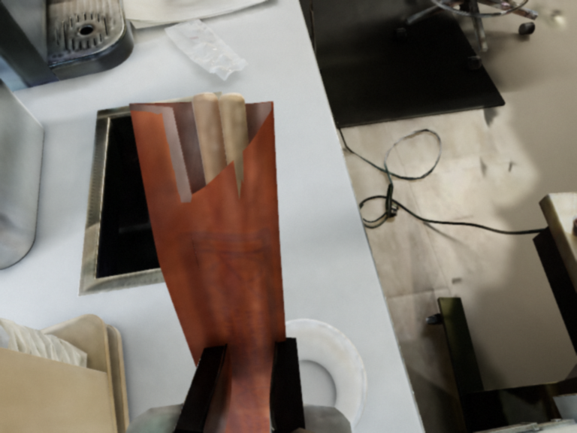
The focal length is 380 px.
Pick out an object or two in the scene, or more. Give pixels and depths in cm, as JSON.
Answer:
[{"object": "tall chair", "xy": [469, 13], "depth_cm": 166.0}, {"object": "red chopstick packet", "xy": [238, 304], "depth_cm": 10.3}, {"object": "clear plastic wrapper", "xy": [210, 53], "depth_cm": 60.2}]

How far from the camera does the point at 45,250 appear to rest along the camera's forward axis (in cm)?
46.1

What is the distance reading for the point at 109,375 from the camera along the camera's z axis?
1.194ft

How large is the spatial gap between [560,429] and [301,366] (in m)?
0.34

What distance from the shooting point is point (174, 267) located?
9.3cm

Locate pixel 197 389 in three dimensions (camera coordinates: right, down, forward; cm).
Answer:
(-2.3, 4.4, 9.7)

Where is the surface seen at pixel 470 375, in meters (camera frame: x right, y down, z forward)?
(0.523, 0.456, 1.093)

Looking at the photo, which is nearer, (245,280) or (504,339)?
(245,280)

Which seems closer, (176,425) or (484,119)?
(176,425)

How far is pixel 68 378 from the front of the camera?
11.73 inches

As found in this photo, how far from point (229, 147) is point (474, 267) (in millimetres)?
1426

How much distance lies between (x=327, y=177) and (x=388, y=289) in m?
0.91

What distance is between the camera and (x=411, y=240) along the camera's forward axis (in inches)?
54.48

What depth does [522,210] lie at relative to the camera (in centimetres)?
142.1

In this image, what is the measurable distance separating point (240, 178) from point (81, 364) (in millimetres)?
366

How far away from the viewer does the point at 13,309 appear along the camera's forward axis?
428 mm

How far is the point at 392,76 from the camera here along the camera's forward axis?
177.4 centimetres

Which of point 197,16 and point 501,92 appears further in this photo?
point 501,92
